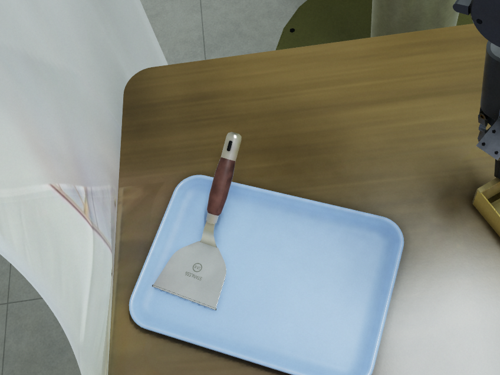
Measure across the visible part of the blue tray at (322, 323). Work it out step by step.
Physical size ≈ 22.2 cm
Opposite edges: (245, 360), (286, 194)
Apparent size = √((286 − 245)² + (360 − 194)²) = 171 px
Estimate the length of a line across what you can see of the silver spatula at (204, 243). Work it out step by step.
Physical size ≈ 19.4 cm
Opposite edges: (184, 298), (236, 157)
Apparent size = √((236 − 184)² + (298 − 157)²) = 150 px
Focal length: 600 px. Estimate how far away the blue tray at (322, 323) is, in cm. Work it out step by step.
Distance = focal length × physical size / apparent size = 600 × 22.2 / 171 = 77.9 cm
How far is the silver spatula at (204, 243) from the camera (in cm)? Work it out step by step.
Distance = focal length × physical size / apparent size = 600 × 19.4 / 150 = 77.6 cm
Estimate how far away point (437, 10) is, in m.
1.003
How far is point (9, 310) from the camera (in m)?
1.618
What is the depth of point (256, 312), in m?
0.748
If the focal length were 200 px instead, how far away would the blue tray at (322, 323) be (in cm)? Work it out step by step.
Distance = focal length × physical size / apparent size = 200 × 22.2 / 171 = 26.0 cm
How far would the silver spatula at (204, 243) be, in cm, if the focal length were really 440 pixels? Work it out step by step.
Distance = focal length × physical size / apparent size = 440 × 19.4 / 150 = 56.9 cm
